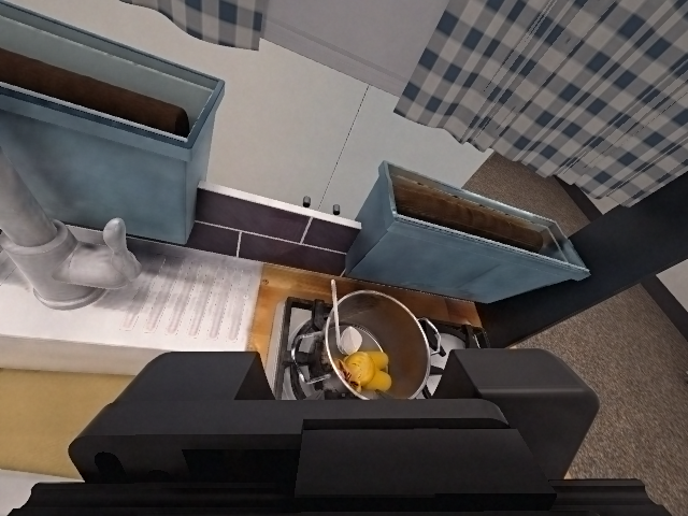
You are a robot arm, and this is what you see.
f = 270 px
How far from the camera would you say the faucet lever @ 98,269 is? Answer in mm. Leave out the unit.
209
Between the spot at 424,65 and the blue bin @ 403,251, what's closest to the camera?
spot at 424,65
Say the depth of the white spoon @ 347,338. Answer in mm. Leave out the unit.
270
